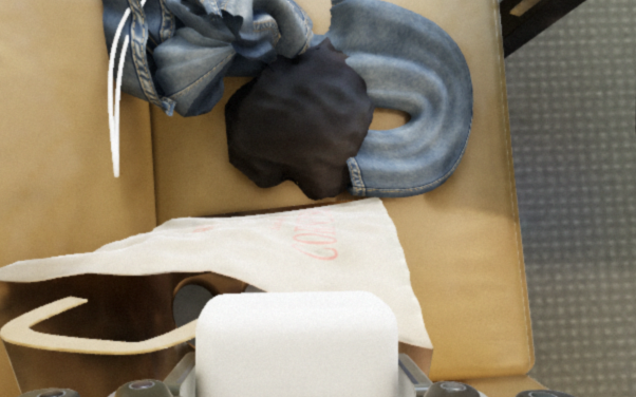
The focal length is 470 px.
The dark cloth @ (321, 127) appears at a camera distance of 0.562 m.
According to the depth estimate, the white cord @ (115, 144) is 0.401 m from the camera.
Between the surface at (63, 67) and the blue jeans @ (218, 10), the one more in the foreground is the surface at (63, 67).
